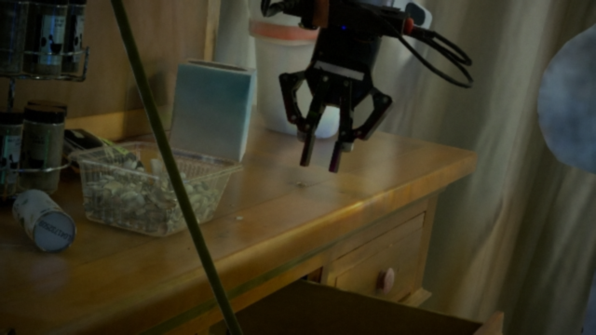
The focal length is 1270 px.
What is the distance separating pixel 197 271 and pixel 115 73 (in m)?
0.66

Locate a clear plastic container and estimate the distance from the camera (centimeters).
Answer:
(98, 162), 132.6 centimeters

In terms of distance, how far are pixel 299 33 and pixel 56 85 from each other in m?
0.59

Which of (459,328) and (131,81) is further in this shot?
(131,81)

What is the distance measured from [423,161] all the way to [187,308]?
1.02 metres

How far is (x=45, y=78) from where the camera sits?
1.34 meters

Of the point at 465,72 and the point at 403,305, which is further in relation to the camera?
the point at 403,305

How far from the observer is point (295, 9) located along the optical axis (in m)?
1.37

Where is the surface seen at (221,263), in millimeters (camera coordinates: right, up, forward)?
(-78, -98, 1288)

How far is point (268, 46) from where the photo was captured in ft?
7.23

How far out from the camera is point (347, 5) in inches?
53.59

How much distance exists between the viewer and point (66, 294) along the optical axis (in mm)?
1085

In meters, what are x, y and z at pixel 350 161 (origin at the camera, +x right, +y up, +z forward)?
(0.085, 0.010, 2.056)

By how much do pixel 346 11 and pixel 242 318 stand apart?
2.007 ft

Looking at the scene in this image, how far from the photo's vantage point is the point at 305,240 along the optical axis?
1.53 m

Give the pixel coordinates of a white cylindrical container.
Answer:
(55, 229)

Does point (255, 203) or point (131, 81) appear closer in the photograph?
point (255, 203)

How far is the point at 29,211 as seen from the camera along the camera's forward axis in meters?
1.23

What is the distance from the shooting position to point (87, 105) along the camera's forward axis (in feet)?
5.82
